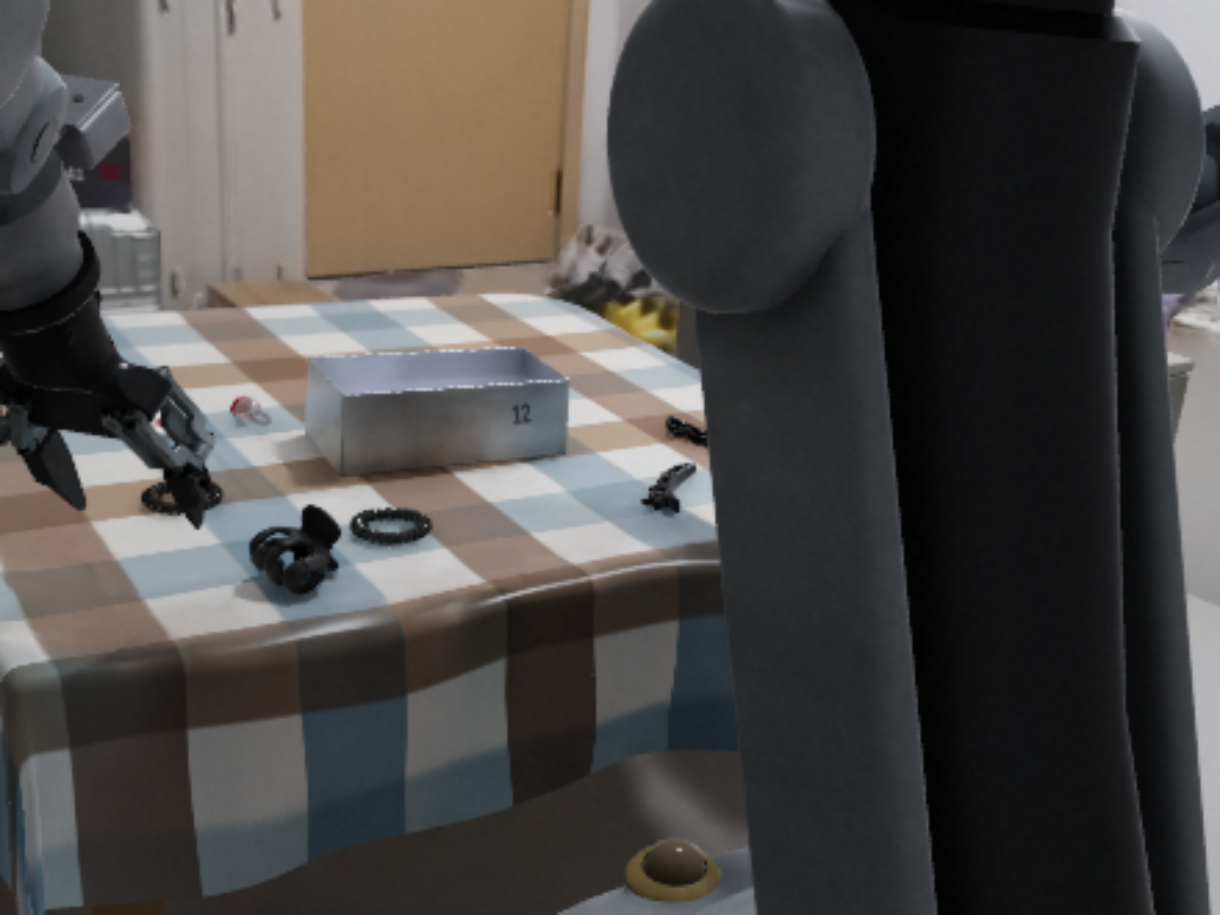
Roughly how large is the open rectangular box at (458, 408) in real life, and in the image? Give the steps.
Actual size: about 20.5 cm
Endpoints: (305, 417), (567, 403)
Size in pixels = sqrt((567 - 305)^2 + (417 - 403)^2) = 262 px
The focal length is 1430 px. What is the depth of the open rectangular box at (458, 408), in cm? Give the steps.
Depth = focal length * actual size / size in pixels = 1430 * 20.5 / 262 = 111.9 cm
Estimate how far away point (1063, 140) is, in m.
0.615
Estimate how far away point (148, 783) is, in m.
0.823
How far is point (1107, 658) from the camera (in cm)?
67.2
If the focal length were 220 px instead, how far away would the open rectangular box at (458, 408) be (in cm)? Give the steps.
Depth = focal length * actual size / size in pixels = 220 * 20.5 / 262 = 17.2 cm
